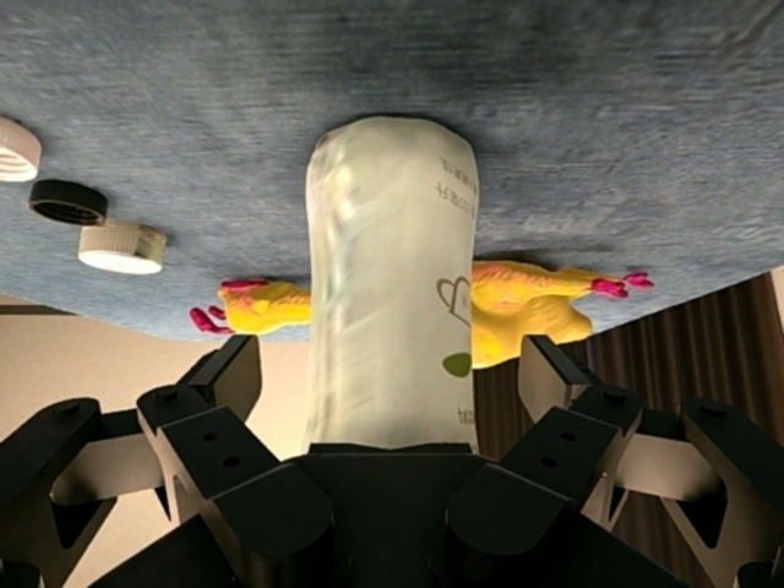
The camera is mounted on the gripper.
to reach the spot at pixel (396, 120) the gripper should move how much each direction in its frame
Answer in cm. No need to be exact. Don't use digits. Zero centimetres right; eight centimetres up; one centimetre forward.
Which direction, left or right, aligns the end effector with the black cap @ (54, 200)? Left.
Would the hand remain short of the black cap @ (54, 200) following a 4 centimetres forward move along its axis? Yes.
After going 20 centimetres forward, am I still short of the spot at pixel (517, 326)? No.
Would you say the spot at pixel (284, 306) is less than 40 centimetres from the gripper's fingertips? Yes.
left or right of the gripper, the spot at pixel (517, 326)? Right.
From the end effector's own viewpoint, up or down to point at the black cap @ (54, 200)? Up.
